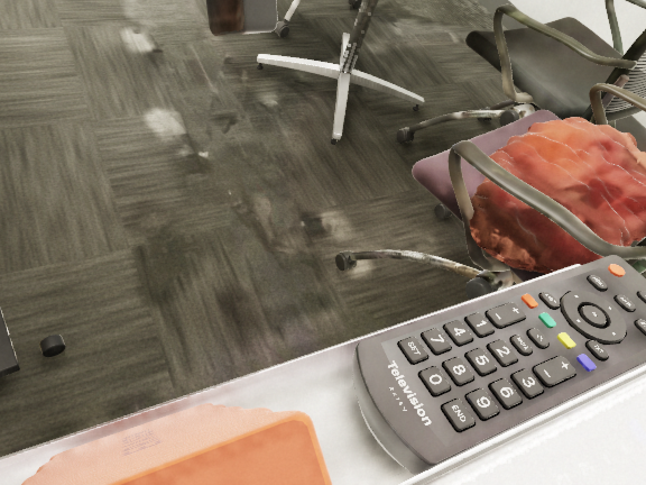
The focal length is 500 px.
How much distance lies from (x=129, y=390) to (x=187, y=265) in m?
0.353

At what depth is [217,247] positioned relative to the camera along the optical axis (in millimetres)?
1346

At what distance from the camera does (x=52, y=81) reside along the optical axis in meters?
1.545

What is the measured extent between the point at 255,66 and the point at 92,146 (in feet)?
2.374

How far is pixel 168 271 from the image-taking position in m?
1.262

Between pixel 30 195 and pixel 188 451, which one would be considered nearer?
pixel 188 451

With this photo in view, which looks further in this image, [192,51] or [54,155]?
[192,51]

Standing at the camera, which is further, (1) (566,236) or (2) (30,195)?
(2) (30,195)

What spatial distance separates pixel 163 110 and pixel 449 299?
3.548 feet

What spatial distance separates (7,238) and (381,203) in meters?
1.077

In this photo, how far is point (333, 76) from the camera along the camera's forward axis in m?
1.870

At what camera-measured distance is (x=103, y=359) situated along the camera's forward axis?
3.559 ft

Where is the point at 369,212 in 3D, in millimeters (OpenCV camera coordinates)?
(145, -94, 1582)

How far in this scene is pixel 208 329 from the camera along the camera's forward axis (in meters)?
1.199

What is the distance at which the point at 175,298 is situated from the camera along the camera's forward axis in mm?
1223

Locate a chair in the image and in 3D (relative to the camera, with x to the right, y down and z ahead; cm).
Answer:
(467,167), at (30.5, -15.9, 108.4)

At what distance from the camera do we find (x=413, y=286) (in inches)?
57.26

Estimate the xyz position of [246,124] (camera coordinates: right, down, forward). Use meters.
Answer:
(-0.263, -0.403, 1.672)
